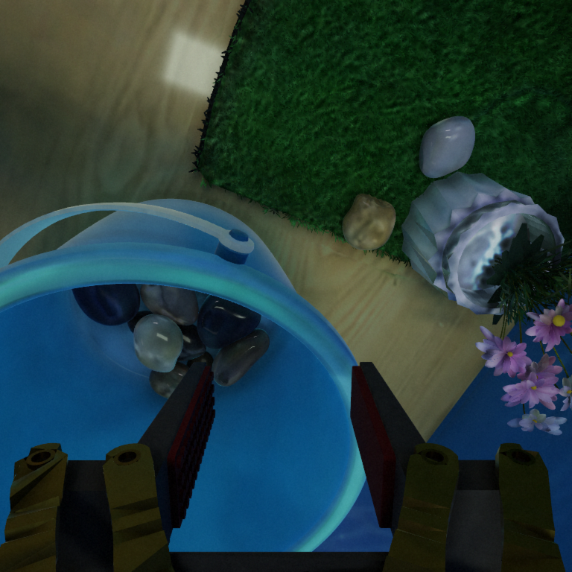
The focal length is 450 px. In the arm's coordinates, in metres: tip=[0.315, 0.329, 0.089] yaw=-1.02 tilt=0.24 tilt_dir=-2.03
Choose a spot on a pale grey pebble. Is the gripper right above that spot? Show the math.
Pale grey pebble: at (160, 331)
Where the gripper would land: (252, 235)
Offset right in the image ≈ -0.072 m
Offset up in the image ≈ -0.065 m
Image right, in the arm's axes = (cos(yaw), sin(yaw)) = (cos(-1.02), sin(-1.02)) = (0.523, -0.852)
Image up, in the arm's axes = (-sin(yaw), cos(yaw)) = (0.852, 0.523)
Move = offset right × image right + offset up × image up = -0.072 × (0.523, -0.852) + (-0.065) × (0.852, 0.523) = (-0.093, 0.027) m
Target = tip + move = (0.315, 0.329) + (-0.093, 0.027) = (0.222, 0.356) m
Distance to move = √((-0.093)² + 0.027²) = 0.097 m
Lined up (within 0.02 m)? 0.097 ≥ 0.02, so no
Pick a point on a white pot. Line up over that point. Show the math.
White pot: at (497, 244)
Where the gripper would land: (252, 235)
Offset right in the image ≈ 0.173 m
Offset up in the image ≈ -0.004 m
Image right, in the arm's axes = (cos(yaw), sin(yaw)) = (cos(-1.02), sin(-1.02)) = (0.523, -0.852)
Image up, in the arm's axes = (-sin(yaw), cos(yaw)) = (0.852, 0.523)
Move = offset right × image right + offset up × image up = 0.173 × (0.523, -0.852) + (-0.004) × (0.852, 0.523) = (0.087, -0.149) m
Target = tip + move = (0.315, 0.329) + (0.087, -0.149) = (0.402, 0.180) m
Distance to move = √(0.087² + (-0.149)²) = 0.173 m
Already lined up (within 0.02 m)? 0.173 ≥ 0.02, so no
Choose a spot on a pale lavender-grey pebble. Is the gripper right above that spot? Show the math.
Pale lavender-grey pebble: at (453, 148)
Where the gripper would land: (252, 235)
Offset right in the image ≈ 0.143 m
Offset up in the image ≈ 0.059 m
Image right, in the arm's axes = (cos(yaw), sin(yaw)) = (cos(-1.02), sin(-1.02)) = (0.523, -0.852)
Image up, in the arm's axes = (-sin(yaw), cos(yaw)) = (0.852, 0.523)
Move = offset right × image right + offset up × image up = 0.143 × (0.523, -0.852) + 0.059 × (0.852, 0.523) = (0.125, -0.091) m
Target = tip + move = (0.315, 0.329) + (0.125, -0.091) = (0.440, 0.238) m
Distance to move = √(0.125² + (-0.091)²) = 0.155 m
Lined up (within 0.02 m)? 0.155 ≥ 0.02, so no
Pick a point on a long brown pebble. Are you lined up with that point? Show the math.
Long brown pebble: at (229, 357)
Where the gripper would land: (252, 235)
Offset right in the image ≈ -0.023 m
Offset up in the image ≈ -0.100 m
Image right, in the arm's axes = (cos(yaw), sin(yaw)) = (cos(-1.02), sin(-1.02)) = (0.523, -0.852)
Image up, in the arm's axes = (-sin(yaw), cos(yaw)) = (0.852, 0.523)
Move = offset right × image right + offset up × image up = -0.023 × (0.523, -0.852) + (-0.100) × (0.852, 0.523) = (-0.097, -0.033) m
Target = tip + move = (0.315, 0.329) + (-0.097, -0.033) = (0.218, 0.296) m
Distance to move = √((-0.097)² + (-0.033)²) = 0.102 m
Lined up (within 0.02 m)? 0.102 ≥ 0.02, so no
